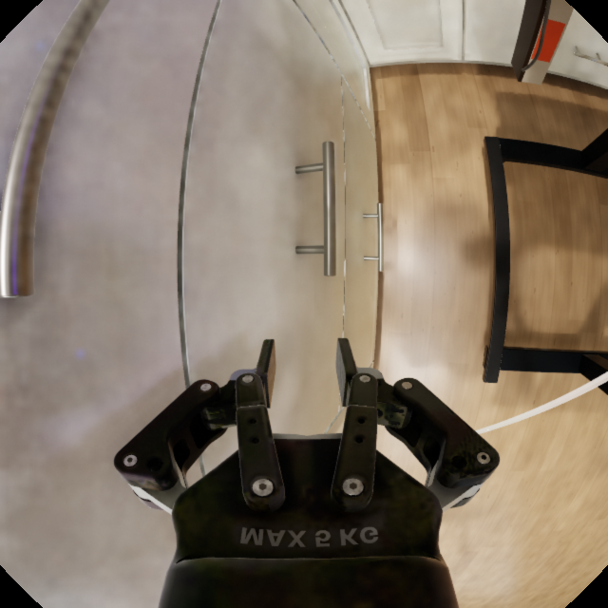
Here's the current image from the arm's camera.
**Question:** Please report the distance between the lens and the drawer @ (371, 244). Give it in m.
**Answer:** 0.589 m

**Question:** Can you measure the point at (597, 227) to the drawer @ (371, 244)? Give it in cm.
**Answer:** 73.8 cm

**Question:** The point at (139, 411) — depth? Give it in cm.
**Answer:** 11.3 cm

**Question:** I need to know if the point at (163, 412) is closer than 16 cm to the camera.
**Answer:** yes

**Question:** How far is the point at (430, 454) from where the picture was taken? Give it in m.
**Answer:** 0.096 m

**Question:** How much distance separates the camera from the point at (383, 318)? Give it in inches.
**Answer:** 31.2 in

